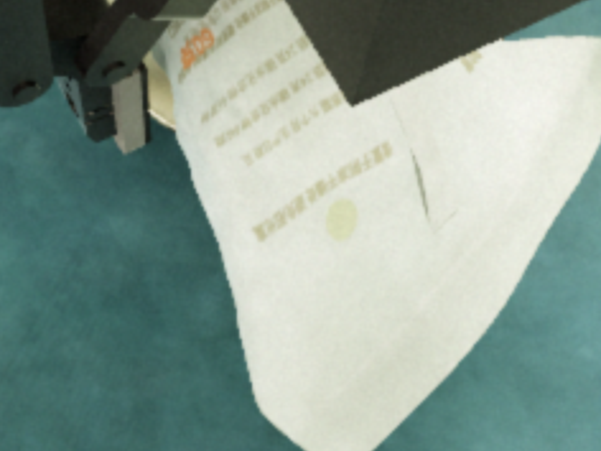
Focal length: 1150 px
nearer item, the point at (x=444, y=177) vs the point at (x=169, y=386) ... the point at (x=444, y=177)
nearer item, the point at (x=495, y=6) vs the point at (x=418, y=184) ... the point at (x=495, y=6)
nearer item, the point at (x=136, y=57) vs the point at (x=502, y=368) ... the point at (x=136, y=57)
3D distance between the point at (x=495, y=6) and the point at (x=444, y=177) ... 12 cm
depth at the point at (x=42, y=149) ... 35 cm
